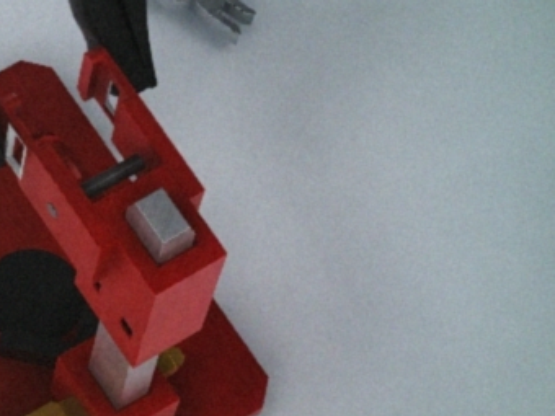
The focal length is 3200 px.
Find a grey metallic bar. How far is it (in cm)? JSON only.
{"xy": [147, 224], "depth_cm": 104.4}
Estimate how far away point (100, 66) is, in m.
1.083
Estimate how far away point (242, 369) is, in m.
1.230
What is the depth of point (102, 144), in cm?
126.0
